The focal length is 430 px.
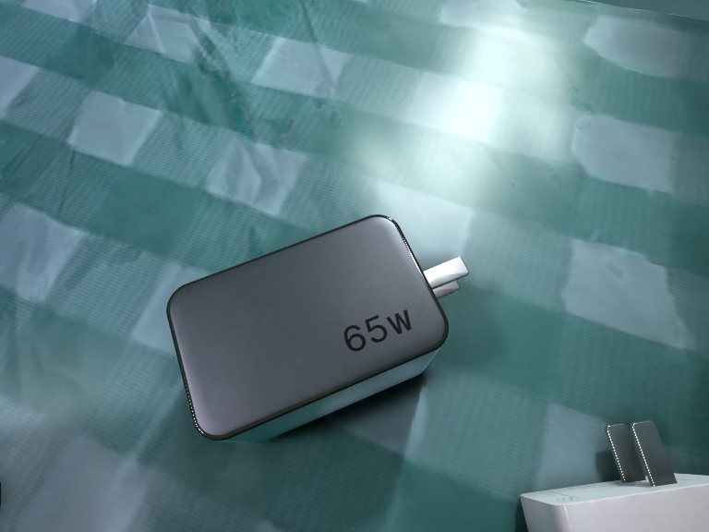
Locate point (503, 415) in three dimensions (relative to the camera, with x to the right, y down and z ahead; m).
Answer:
(0.046, 0.046, 0.132)

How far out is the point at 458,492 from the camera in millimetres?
124

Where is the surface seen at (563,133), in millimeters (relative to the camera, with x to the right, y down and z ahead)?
(85, -54, 174)

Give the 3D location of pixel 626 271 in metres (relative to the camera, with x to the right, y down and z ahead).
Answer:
(0.096, 0.002, 0.150)

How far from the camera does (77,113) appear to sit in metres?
0.18

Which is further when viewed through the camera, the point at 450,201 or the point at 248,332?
the point at 450,201

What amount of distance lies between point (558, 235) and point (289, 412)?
0.12m

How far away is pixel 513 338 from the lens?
142mm

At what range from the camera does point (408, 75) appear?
18.9 cm

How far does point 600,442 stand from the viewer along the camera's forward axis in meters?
0.13

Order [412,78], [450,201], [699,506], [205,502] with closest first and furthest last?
1. [699,506]
2. [205,502]
3. [450,201]
4. [412,78]

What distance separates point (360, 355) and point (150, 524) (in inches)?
3.17

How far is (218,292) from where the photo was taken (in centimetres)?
11.0

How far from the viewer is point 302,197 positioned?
165mm

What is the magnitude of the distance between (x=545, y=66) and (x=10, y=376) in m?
0.24

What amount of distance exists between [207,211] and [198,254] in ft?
0.06

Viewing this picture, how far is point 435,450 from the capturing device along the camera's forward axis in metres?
0.13

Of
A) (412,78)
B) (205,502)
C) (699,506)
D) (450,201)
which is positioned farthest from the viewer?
(412,78)

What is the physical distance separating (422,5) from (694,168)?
5.44 inches

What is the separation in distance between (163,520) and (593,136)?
0.20m

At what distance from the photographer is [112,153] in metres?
0.17

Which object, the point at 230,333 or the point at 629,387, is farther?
the point at 629,387

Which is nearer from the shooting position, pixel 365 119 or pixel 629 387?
pixel 629 387
